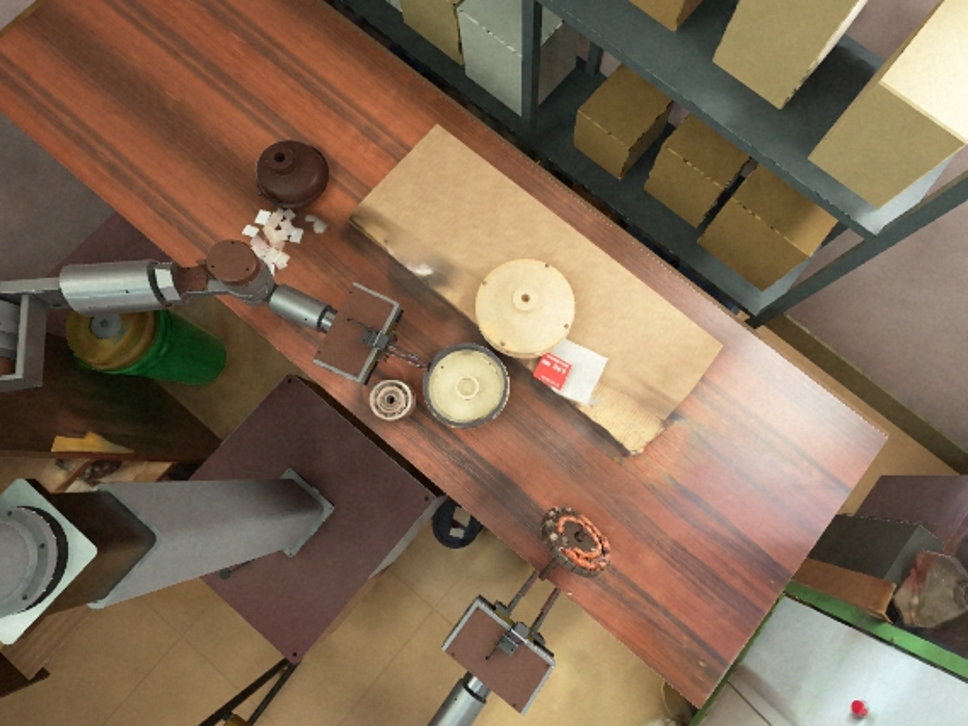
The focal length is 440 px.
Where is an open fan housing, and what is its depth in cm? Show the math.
Position in the image: (462, 389)
Edges: (436, 356), (495, 415)
Size in the image = √((495 - 436)² + (415 - 356)²) = 83 px
True size ≈ 15.4 cm
Distance = focal length × true size / size in the image = 440 × 15.4 / 83 = 81.6 cm
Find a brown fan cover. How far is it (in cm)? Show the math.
Position in the image: (282, 164)
Edges: (292, 139), (292, 207)
Size in the image = 207 - 139 = 68 px
True size ≈ 12.8 cm
Distance = focal length × true size / size in the image = 440 × 12.8 / 68 = 82.8 cm
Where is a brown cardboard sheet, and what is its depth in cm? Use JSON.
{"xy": [650, 343], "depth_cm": 83.5}
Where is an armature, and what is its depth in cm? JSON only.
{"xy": [578, 541], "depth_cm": 71.5}
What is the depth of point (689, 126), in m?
1.059
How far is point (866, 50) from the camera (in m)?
0.832
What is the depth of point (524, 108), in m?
1.119
